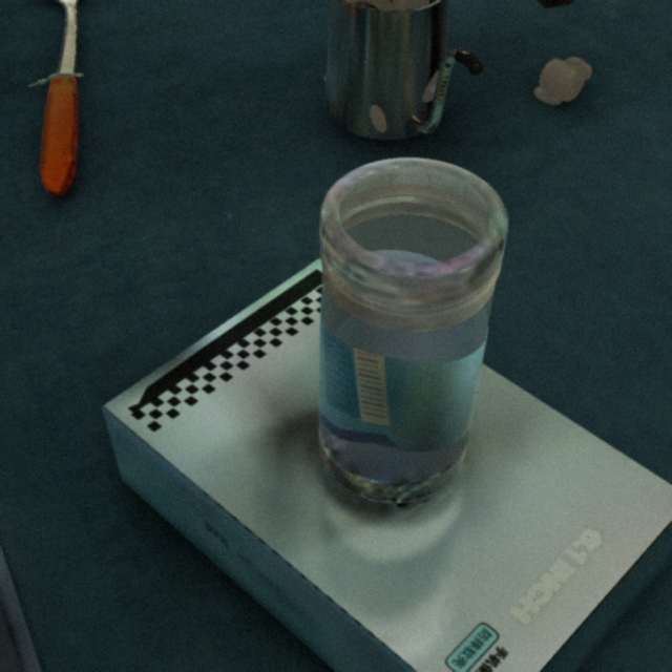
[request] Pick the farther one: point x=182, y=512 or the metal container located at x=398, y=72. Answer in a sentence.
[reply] Between point x=182, y=512 and the metal container located at x=398, y=72, the greater distance from the camera belongs to the metal container located at x=398, y=72.
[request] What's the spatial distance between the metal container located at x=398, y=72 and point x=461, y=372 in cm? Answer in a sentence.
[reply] The direct distance between the metal container located at x=398, y=72 and point x=461, y=372 works out to 28.9cm.
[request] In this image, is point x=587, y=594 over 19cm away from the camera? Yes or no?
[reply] yes
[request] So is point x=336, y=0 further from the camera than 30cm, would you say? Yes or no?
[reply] yes
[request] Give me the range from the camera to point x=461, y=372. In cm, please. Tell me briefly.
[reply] From the lens, point x=461, y=372 is about 33.3cm away.
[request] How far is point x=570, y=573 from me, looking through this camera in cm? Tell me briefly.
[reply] The camera sees point x=570, y=573 at a depth of 35.7cm.
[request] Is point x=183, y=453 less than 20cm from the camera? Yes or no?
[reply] no
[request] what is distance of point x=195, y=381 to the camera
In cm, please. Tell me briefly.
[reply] The distance between the lens and point x=195, y=381 is 41.6cm.
